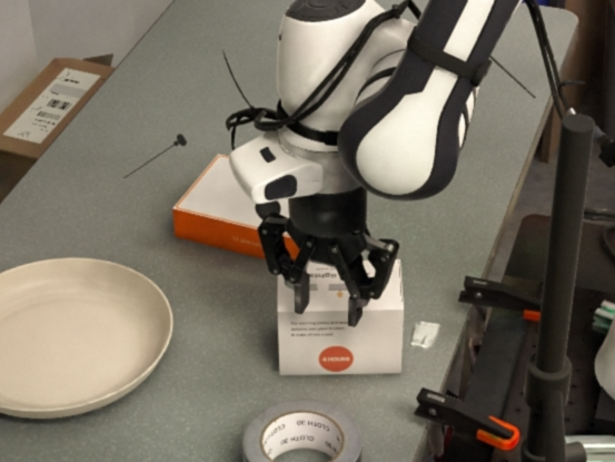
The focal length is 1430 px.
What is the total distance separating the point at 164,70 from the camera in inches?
80.46

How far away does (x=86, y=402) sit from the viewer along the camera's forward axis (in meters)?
1.453

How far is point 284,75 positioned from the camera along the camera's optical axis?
124.8 centimetres

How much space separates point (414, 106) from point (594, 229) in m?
0.643

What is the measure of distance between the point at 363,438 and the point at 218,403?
0.522 feet

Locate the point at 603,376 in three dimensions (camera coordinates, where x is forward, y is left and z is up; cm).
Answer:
(142.0, -29.5, -14.5)

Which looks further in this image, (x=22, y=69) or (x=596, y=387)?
(x=22, y=69)

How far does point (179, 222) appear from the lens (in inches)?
67.53

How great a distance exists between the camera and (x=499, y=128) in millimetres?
1913

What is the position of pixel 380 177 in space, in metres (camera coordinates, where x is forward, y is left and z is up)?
(1.167, -0.060, 0.044)

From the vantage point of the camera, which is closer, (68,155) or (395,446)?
(395,446)

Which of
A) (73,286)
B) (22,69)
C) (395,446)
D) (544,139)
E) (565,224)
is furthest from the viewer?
(544,139)

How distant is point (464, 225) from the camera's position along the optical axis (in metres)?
1.742

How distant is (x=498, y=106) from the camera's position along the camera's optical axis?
1.957 metres

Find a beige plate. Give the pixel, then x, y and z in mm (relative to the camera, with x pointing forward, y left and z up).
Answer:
[56,362], at (1546, 270, -141)

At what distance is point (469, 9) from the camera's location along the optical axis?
1.090 meters

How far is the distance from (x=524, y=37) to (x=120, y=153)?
2.091ft

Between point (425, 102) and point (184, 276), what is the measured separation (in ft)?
1.996
